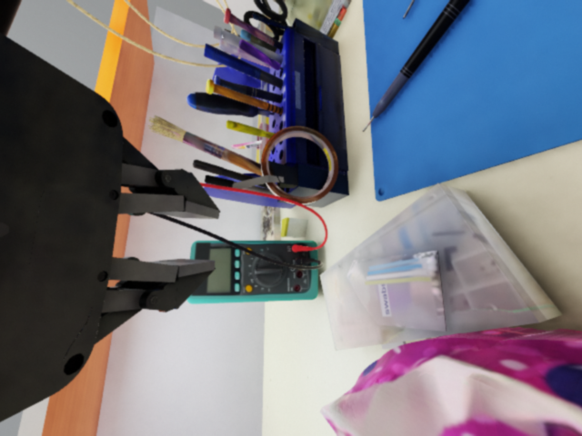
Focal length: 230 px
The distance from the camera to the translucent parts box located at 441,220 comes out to 145 mm.
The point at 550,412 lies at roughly 67 mm from the camera.
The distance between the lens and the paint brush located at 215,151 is 265 mm.
